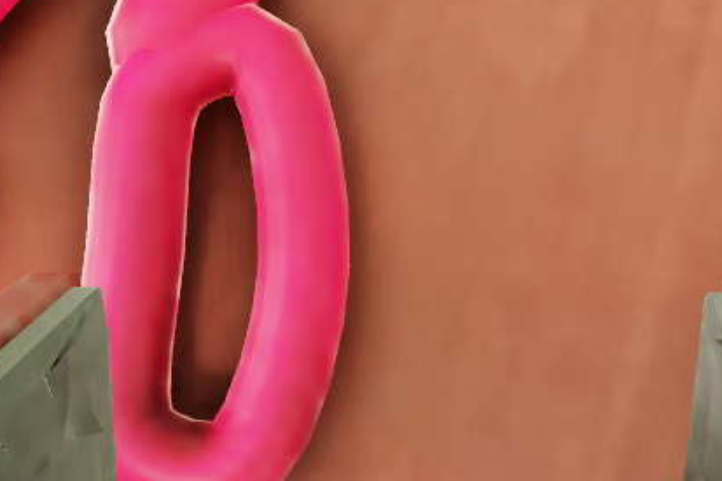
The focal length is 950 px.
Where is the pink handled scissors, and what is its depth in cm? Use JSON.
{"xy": [137, 209], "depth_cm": 12.8}
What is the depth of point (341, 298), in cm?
13.3
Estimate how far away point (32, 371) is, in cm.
6.2
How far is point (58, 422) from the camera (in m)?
0.067
